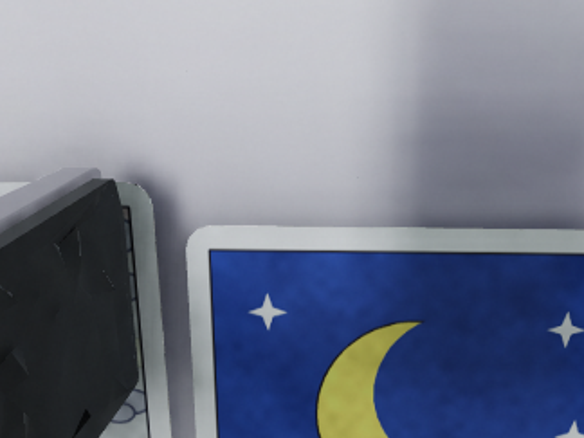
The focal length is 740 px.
The surface at <428, 406> and the surface at <359, 267> sit about 0.021 m from each other.
The distance separating the surface at <552, 154> and the surface at <458, 152> is roughly 0.011 m.
From the viewpoint of this photo, the surface at <520, 413> is 0.094 m away.
Seen from the camera, the surface at <458, 152> lies at a depth of 0.088 m.
